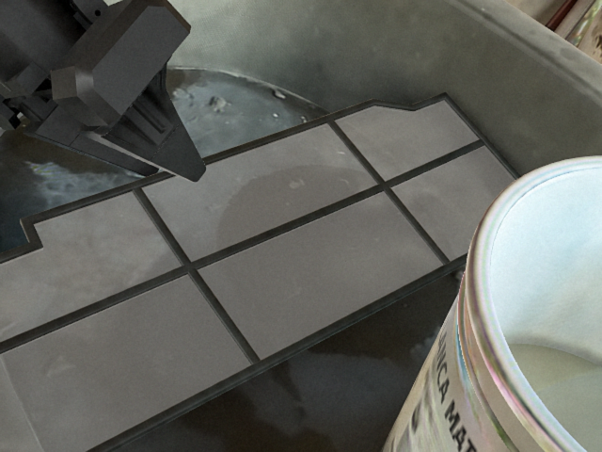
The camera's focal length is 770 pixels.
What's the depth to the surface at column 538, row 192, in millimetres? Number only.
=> 317
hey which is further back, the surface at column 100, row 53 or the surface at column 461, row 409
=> surface at column 100, row 53
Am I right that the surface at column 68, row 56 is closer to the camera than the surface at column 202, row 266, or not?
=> yes
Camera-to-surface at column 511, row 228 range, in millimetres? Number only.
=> 325
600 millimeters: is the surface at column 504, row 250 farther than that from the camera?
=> no
